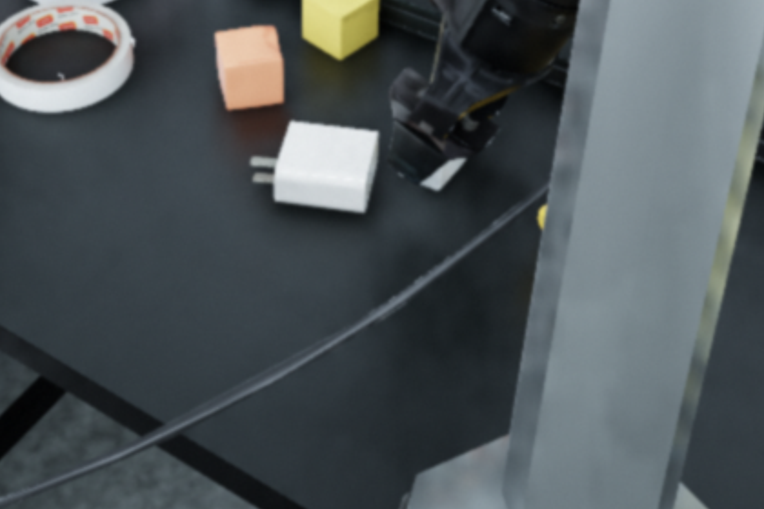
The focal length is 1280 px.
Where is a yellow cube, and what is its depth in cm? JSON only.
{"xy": [350, 26], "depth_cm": 79.3}
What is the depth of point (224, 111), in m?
0.78
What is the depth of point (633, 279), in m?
0.28
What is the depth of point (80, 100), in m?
0.78
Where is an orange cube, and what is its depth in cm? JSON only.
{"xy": [250, 71], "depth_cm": 75.9}
